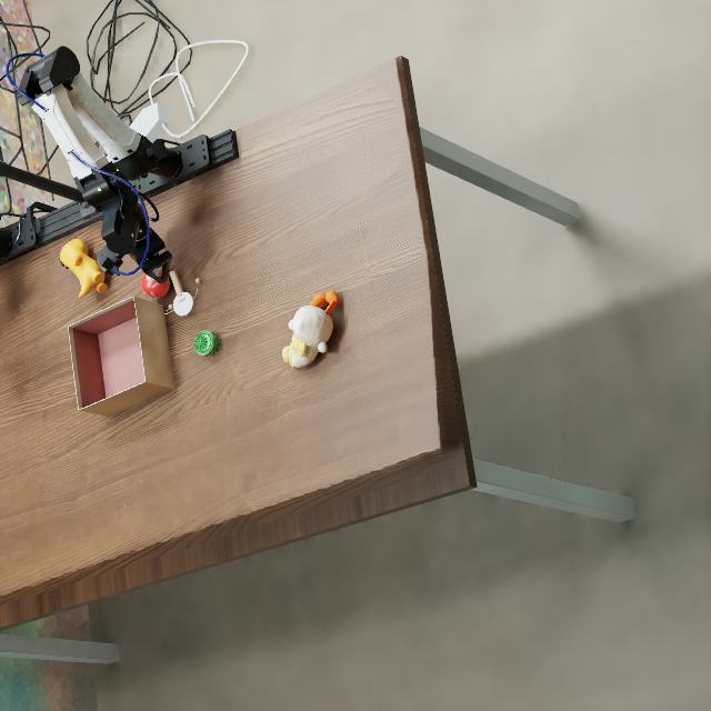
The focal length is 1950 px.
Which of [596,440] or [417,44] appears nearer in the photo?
[596,440]

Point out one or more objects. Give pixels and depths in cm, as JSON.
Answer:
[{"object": "white plush duck", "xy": [314, 333], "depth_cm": 374.4}, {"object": "orange dinosaur toy", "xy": [87, 277], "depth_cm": 413.4}, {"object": "open box container", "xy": [128, 352], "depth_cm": 410.0}, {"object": "white rattle drum", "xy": [184, 300], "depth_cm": 402.1}]

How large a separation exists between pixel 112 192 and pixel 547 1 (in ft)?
4.24

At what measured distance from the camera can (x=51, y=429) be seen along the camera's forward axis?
13.768 ft

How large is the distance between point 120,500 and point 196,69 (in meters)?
1.56

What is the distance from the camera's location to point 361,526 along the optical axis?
4610 millimetres

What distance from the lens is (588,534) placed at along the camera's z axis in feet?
13.95

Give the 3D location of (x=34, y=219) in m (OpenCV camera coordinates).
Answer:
(-0.706, -0.300, 4.294)

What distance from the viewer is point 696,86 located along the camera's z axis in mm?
4290

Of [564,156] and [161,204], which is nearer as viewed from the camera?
[161,204]

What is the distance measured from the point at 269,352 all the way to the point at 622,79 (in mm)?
1122

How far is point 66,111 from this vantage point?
3797mm

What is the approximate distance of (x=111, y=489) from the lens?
159.96 inches

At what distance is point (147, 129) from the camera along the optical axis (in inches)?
204.70

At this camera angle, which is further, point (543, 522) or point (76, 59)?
point (543, 522)

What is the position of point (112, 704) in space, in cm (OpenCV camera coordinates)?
(-61.8, 89.0, 496.7)

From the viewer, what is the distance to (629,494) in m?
4.21

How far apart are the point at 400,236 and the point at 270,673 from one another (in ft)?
4.62
